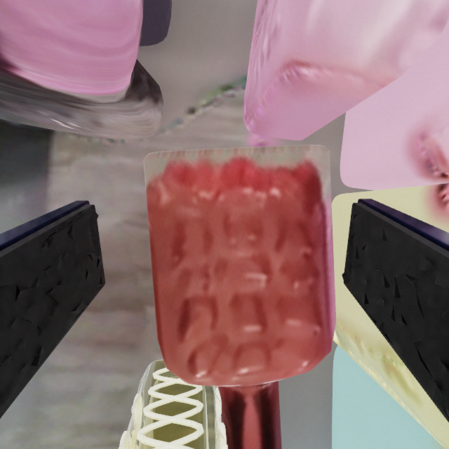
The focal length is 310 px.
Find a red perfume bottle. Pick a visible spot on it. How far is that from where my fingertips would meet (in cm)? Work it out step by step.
Where the fingertips would meet: pixel (223, 244), depth ~ 9.1 cm
Red perfume bottle: pixel (222, 276), depth ~ 9.5 cm
Ahead = object depth - fingertip depth = 9.5 - 9.1 = 0.4 cm
Right of the fingertips ~ 0.0 cm
Down from the fingertips ~ 1.0 cm
Straight-line distance = sqrt(ahead**2 + right**2 + down**2) = sqrt(0.4**2 + 0.0**2 + 1.0**2) = 1.1 cm
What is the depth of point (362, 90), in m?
0.069
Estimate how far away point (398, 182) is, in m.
0.097
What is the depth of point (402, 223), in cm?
6.6
